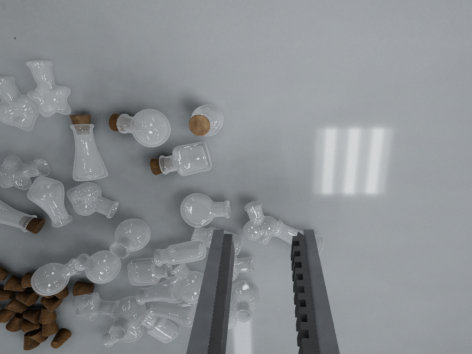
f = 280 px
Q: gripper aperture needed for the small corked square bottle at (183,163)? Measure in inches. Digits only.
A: 0.6
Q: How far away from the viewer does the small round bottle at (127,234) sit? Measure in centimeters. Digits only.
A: 15.1
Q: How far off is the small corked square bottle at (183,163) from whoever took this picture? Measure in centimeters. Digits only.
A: 14.5
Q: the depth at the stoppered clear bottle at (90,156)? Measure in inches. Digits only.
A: 5.6
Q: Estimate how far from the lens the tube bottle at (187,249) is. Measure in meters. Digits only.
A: 0.161
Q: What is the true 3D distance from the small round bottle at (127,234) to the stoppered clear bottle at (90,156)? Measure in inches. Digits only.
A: 1.7
